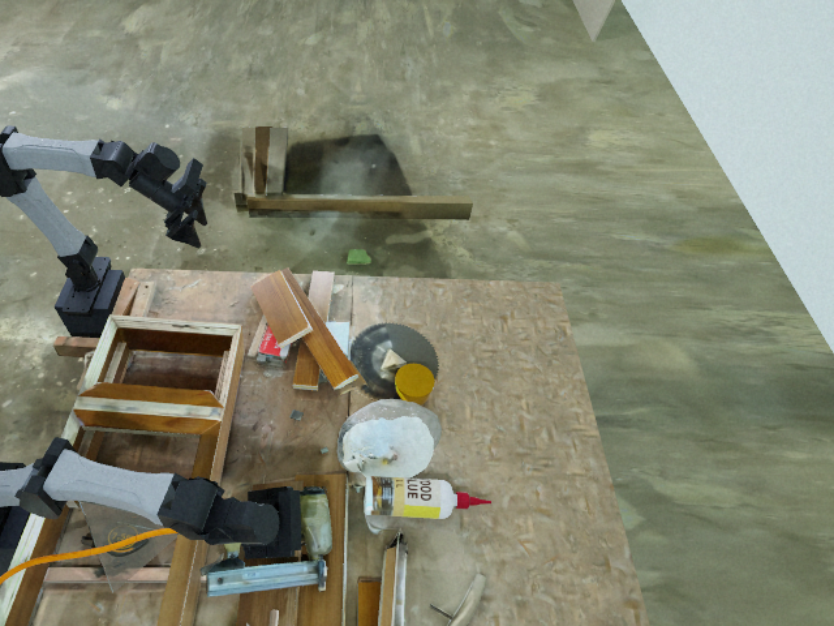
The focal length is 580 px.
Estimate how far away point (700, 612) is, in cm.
184.0
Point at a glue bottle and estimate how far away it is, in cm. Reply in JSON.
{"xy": [428, 496], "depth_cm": 115.2}
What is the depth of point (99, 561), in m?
1.122
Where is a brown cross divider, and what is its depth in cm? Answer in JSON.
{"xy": [95, 406], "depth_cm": 118.6}
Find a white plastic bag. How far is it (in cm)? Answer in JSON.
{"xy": [415, 446], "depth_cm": 114.5}
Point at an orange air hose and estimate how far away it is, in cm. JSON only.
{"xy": [25, 564], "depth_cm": 94.9}
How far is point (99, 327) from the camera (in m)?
1.583
